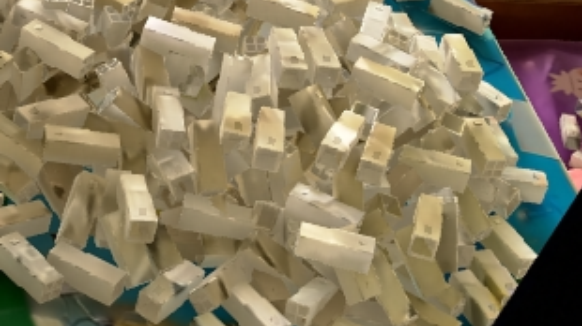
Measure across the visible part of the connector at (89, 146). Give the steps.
Physical size: about 2.7 cm
Edges: (41, 142), (119, 150)
Size in pixels = sqrt((119 - 41)^2 + (150 - 142)^2) = 78 px
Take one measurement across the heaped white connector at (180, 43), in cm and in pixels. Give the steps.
Physical size: about 2.6 cm
Edges: (143, 32), (212, 53)
Size in pixels = sqrt((212 - 143)^2 + (53 - 32)^2) = 72 px
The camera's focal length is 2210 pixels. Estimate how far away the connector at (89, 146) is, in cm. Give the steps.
Depth = focal length * physical size / size in pixels = 2210 * 2.7 / 78 = 76.5 cm
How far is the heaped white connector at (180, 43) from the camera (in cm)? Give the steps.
Depth = focal length * physical size / size in pixels = 2210 * 2.6 / 72 = 79.8 cm
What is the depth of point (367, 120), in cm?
81.5
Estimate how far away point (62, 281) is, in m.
0.741
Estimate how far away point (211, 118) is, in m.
0.815
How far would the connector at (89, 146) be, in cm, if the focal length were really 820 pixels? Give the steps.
Depth = focal length * physical size / size in pixels = 820 * 2.7 / 78 = 28.4 cm
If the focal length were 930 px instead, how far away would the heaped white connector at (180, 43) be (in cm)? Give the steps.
Depth = focal length * physical size / size in pixels = 930 * 2.6 / 72 = 33.6 cm
